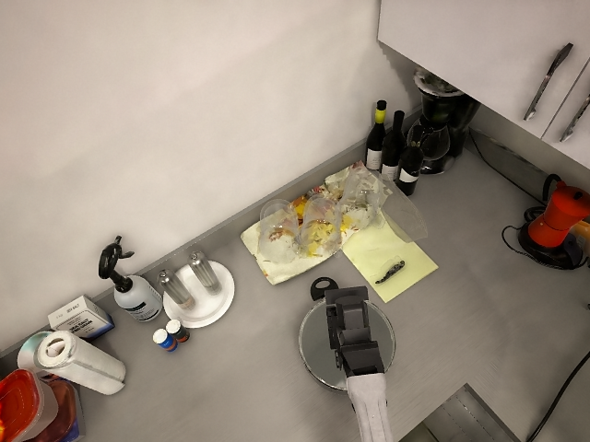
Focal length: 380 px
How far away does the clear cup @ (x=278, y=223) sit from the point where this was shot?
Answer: Estimated at 1.097 m.
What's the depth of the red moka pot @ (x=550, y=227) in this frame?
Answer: Roughly 1.116 m.
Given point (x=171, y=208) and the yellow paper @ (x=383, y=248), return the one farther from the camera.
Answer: The farther one is the yellow paper @ (x=383, y=248).
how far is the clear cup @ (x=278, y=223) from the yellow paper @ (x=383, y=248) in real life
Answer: approx 0.381 m
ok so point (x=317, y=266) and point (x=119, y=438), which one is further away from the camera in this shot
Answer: I think point (x=317, y=266).
